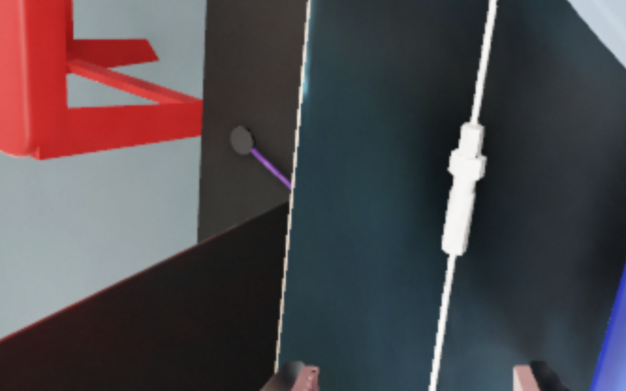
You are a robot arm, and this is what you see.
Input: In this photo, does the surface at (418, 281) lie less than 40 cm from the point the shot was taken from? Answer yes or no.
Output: yes
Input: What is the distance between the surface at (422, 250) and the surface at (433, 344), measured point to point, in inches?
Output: 1.1 in
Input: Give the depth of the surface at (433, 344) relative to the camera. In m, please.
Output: 0.219 m
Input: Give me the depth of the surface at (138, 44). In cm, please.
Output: 126.7 cm
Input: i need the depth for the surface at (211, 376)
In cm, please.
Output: 39.3 cm
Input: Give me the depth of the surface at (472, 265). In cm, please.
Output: 20.5 cm
